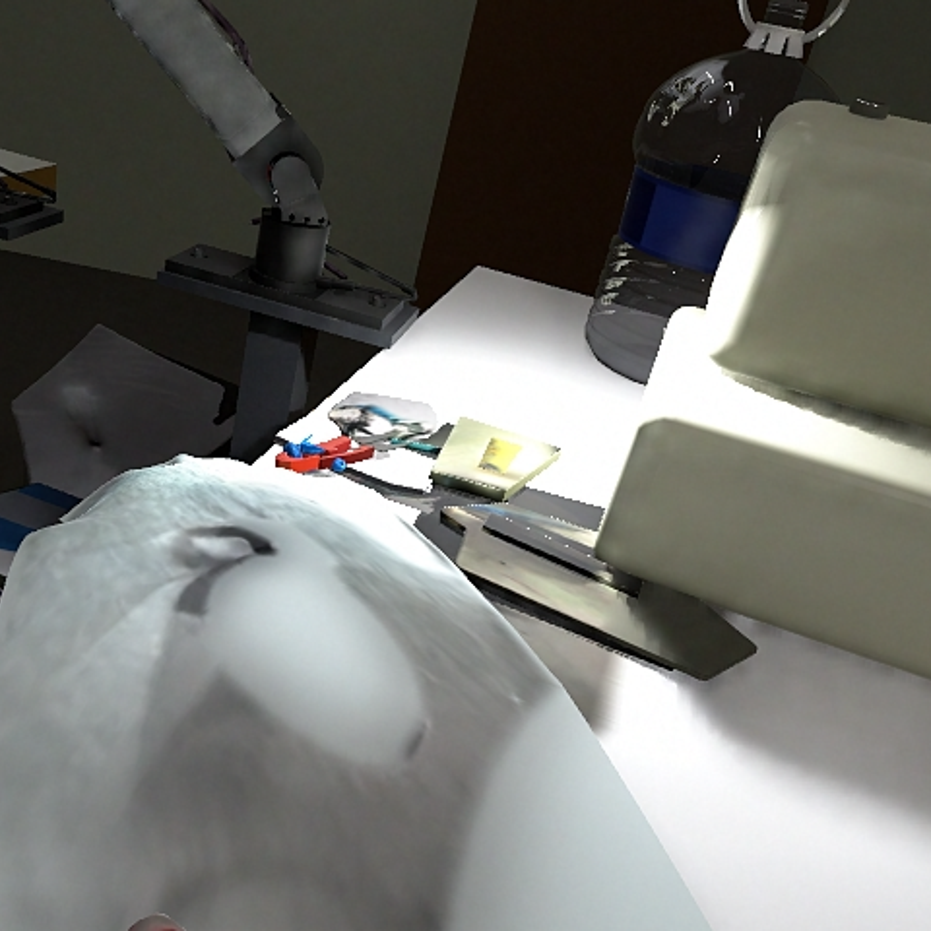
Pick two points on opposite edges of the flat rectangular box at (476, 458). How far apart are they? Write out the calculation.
Physical size: about 6.7 cm
Endpoints: (442, 447), (534, 477)
Size in pixels = sqrt((534 - 442)^2 + (477 - 447)^2) = 97 px
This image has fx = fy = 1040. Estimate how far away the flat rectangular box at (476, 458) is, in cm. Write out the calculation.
Distance from the camera = focal length * physical size / size in pixels = 1040 * 6.7 / 97 = 71.8 cm
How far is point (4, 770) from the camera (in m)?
0.398
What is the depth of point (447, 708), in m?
0.452
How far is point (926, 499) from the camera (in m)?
0.551
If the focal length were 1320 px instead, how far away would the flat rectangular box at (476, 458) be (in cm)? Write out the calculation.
Distance from the camera = focal length * physical size / size in pixels = 1320 * 6.7 / 97 = 91.2 cm
